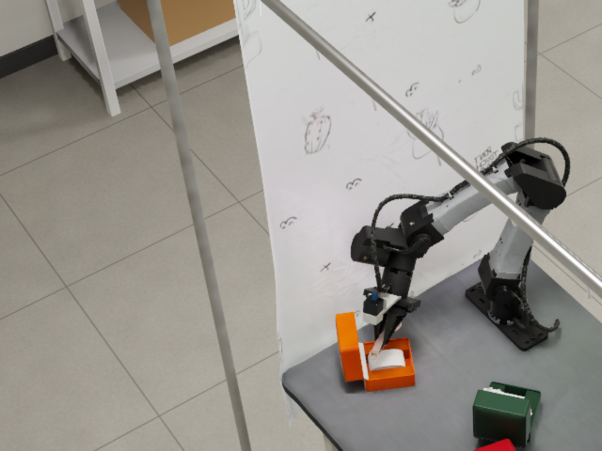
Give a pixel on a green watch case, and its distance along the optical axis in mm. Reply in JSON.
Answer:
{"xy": [496, 409], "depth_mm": 2455}

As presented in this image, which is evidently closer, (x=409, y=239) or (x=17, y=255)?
(x=409, y=239)

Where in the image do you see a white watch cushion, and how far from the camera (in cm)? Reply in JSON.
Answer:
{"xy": [397, 358], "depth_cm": 269.1}

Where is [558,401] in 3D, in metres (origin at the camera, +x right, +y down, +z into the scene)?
(0.501, 0.343, 2.625)

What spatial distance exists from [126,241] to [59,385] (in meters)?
0.575

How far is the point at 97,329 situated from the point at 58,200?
1.950ft

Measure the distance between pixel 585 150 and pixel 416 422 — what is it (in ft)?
6.081

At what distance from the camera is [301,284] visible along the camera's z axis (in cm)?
261.9

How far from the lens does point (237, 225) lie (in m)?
4.143

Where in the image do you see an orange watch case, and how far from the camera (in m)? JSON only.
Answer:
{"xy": [351, 354], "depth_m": 2.602}

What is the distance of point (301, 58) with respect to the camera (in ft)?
7.484

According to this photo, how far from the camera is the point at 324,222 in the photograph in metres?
2.542

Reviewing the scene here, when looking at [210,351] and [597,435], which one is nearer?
[597,435]

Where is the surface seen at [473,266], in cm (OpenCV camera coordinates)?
(37.2, 8.8, 290.6)

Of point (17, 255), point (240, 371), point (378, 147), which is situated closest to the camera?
point (378, 147)

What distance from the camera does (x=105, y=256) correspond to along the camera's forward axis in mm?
4104

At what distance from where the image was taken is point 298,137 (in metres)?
2.383

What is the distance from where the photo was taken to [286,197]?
2.449m

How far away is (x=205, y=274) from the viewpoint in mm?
2587

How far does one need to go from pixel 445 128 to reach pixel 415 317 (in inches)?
17.33
